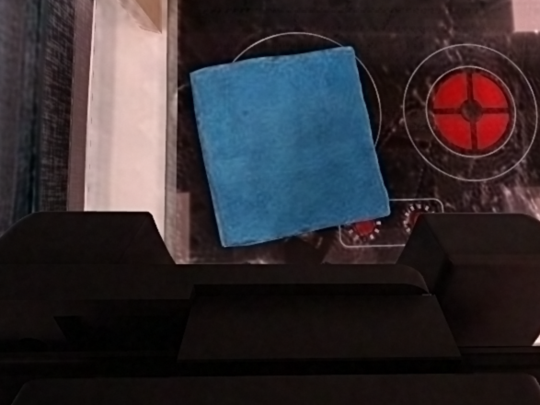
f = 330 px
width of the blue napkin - 0.104m
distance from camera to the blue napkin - 0.201m
